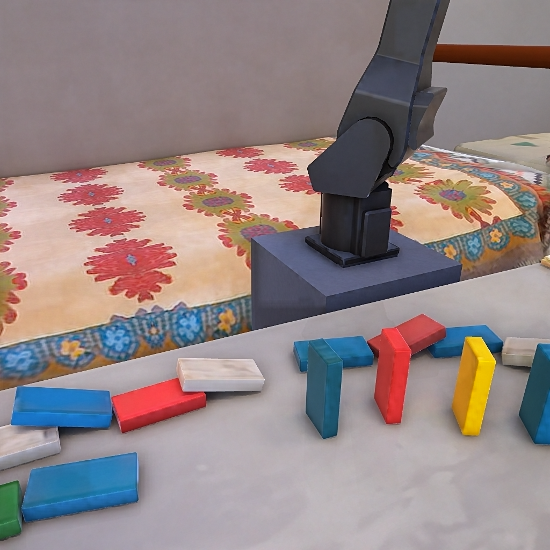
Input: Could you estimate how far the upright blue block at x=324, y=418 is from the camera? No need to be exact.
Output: Relative to the camera, the upright blue block at x=324, y=418 sits at a depth of 0.24 m.
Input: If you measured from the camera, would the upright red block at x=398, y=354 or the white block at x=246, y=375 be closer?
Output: Checking the upright red block at x=398, y=354 against the white block at x=246, y=375, the one with less depth is the upright red block.
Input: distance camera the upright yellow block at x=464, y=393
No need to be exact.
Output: Judging by eye, the upright yellow block at x=464, y=393 is 0.25 m from the camera.
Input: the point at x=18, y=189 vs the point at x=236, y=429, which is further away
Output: Comparing the point at x=18, y=189 with the point at x=236, y=429, the object at greater depth is the point at x=18, y=189.
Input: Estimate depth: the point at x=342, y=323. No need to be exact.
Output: The point at x=342, y=323 appears at a camera distance of 0.34 m.
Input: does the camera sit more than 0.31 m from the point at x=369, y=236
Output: Yes.
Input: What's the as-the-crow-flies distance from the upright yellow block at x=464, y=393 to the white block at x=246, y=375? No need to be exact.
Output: The straight-line distance between the upright yellow block at x=464, y=393 and the white block at x=246, y=375 is 0.11 m.
